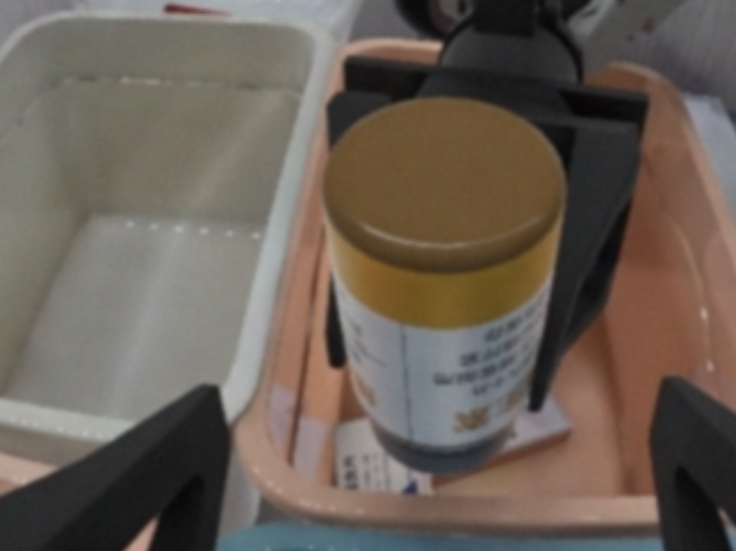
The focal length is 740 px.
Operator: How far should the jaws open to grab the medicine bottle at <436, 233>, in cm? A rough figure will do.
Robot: 5 cm
